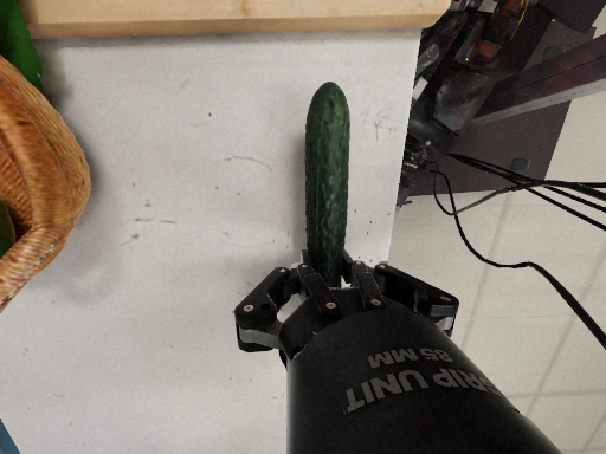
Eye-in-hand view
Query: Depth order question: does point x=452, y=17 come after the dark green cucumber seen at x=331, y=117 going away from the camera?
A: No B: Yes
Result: B
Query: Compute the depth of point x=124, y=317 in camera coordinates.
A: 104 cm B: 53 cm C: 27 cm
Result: C
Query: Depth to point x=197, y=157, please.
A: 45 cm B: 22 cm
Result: B
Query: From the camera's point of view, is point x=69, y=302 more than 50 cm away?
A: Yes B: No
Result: B
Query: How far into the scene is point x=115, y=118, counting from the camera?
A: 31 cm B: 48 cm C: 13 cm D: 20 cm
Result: D
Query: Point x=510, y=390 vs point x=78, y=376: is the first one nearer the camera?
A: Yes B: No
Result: B
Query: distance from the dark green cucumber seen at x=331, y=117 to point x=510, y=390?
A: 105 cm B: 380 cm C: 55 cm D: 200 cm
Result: D
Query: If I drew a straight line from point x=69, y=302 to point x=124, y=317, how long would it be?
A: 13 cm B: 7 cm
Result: B
